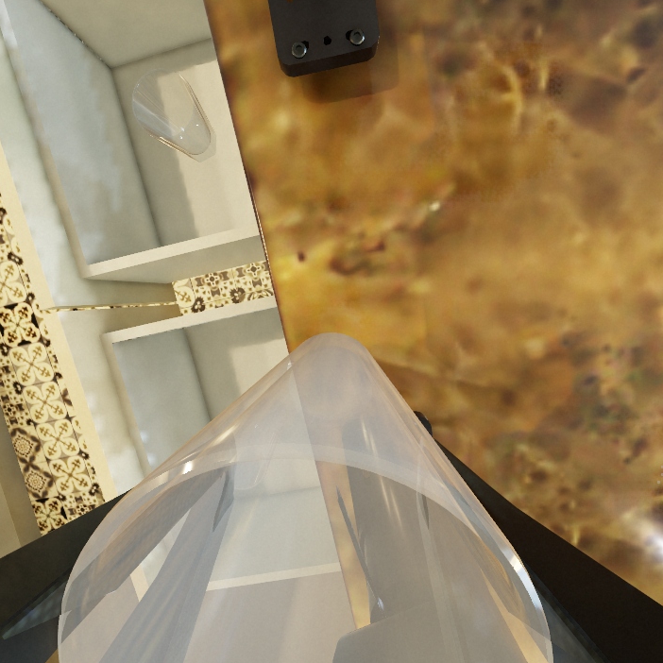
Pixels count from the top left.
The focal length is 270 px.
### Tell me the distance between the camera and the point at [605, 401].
Roughly 23.1 cm

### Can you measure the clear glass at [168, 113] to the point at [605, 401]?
Roughly 59.2 cm

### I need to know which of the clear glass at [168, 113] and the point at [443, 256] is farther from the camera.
The clear glass at [168, 113]

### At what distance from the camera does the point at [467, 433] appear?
Roughly 24.0 cm

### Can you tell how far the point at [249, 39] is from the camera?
Roughly 20.4 cm

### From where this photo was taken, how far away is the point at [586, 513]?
Roughly 24.5 cm

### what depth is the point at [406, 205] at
Roughly 21.6 cm

